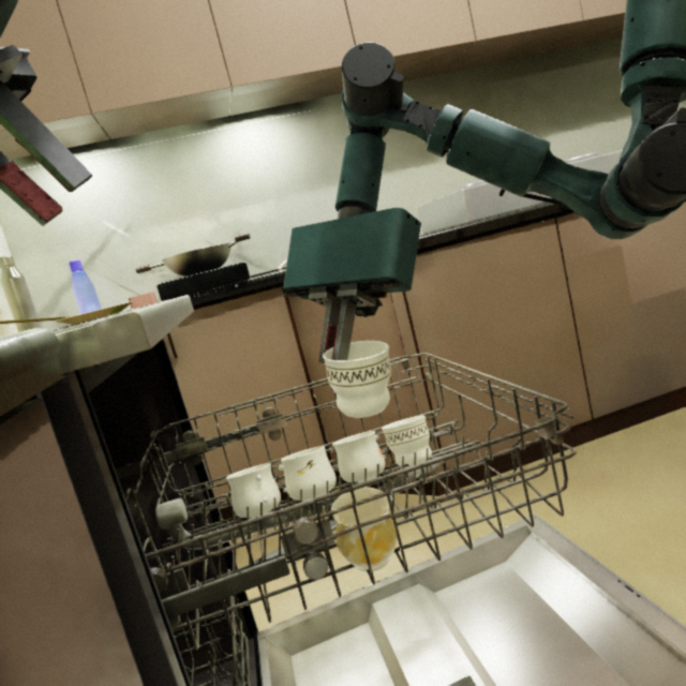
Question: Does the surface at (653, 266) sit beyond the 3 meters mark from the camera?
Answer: no

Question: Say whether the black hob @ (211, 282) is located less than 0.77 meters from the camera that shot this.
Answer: no

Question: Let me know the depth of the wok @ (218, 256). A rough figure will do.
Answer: 1.9 meters

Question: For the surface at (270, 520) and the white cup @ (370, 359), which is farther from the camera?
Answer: the surface at (270, 520)

